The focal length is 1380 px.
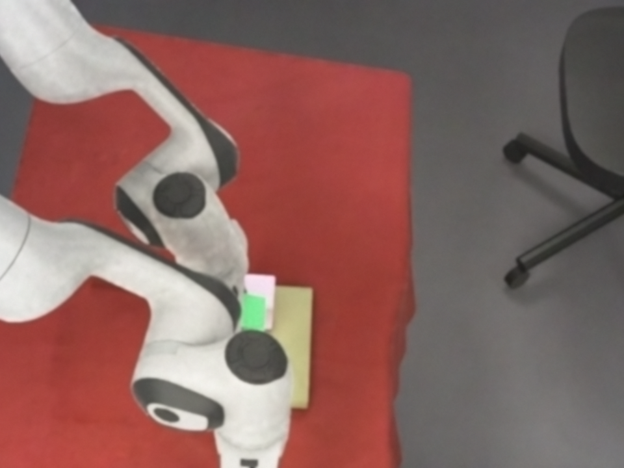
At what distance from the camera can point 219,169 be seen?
72.85 inches

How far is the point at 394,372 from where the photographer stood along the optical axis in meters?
2.283

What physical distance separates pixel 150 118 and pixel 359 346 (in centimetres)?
56.1

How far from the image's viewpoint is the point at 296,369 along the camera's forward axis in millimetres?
2064

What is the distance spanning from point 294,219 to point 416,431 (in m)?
0.794

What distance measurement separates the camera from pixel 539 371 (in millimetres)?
2971

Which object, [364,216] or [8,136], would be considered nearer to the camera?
[364,216]

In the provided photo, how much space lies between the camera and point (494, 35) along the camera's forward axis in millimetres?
3556

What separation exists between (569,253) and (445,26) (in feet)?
2.452

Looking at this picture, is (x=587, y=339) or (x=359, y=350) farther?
(x=587, y=339)

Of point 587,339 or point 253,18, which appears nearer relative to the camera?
point 587,339

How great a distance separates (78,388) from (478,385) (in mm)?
1138

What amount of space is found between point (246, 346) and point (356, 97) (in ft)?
3.224

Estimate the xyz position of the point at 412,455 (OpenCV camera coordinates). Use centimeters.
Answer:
(20.6, 45.4, 283.7)

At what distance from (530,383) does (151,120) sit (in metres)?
1.079

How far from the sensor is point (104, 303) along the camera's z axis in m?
2.137

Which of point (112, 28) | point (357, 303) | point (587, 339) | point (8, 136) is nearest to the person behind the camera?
point (357, 303)

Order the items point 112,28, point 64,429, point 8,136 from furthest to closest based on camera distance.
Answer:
point 8,136 → point 112,28 → point 64,429

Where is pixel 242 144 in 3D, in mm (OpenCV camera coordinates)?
(-117, -151, 2338)

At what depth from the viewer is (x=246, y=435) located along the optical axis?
157.8 centimetres

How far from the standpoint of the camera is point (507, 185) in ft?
10.721

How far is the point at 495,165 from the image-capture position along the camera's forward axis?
3302mm

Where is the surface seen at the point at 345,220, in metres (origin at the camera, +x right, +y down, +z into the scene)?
(0.055, -0.022, 2.257)
